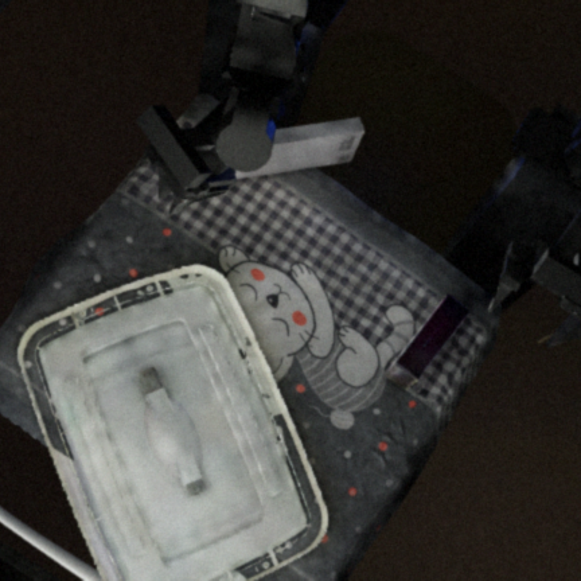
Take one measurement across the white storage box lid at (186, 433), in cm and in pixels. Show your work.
Physical size ≈ 28.5 cm
Endpoints: (62, 483), (281, 395)
Size in pixels = √((281 - 62)² + (483 - 395)²) = 236 px
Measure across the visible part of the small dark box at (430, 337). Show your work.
Physical size ≈ 13.0 cm
Endpoints: (396, 383), (459, 301)
Size in pixels = √((459 - 396)² + (383 - 301)²) = 103 px
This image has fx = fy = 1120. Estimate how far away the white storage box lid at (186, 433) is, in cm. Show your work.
Distance = focal length × physical size / size in pixels = 1120 × 28.5 / 236 = 135.3 cm
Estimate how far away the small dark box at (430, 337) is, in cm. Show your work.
Distance = focal length × physical size / size in pixels = 1120 × 13.0 / 103 = 141.4 cm
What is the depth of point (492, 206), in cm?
165.7
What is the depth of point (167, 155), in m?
1.15
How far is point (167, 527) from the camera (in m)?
1.33
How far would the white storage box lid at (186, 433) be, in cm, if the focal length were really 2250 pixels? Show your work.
Distance = focal length × physical size / size in pixels = 2250 × 28.5 / 236 = 271.7 cm
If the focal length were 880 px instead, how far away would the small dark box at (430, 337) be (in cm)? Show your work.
Distance = focal length × physical size / size in pixels = 880 × 13.0 / 103 = 111.1 cm
